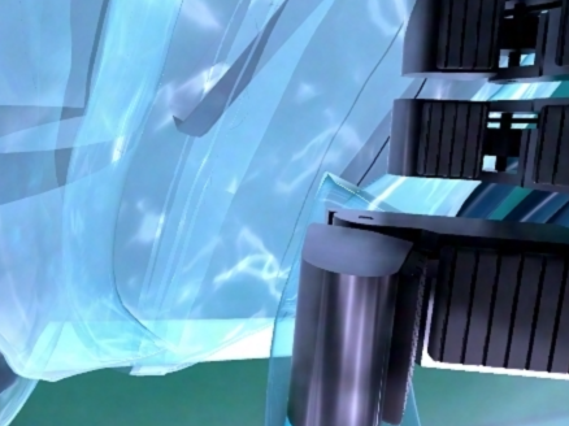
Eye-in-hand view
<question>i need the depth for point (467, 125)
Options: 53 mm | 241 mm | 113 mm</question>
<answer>113 mm</answer>
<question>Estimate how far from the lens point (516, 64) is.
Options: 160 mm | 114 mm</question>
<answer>114 mm</answer>
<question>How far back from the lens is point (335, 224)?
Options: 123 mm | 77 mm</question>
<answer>77 mm</answer>
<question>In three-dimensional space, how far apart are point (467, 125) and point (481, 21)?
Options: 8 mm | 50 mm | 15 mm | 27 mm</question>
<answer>27 mm</answer>
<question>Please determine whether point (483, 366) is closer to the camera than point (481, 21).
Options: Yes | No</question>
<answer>Yes</answer>
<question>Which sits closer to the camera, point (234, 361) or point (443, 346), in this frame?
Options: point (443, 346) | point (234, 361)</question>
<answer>point (443, 346)</answer>
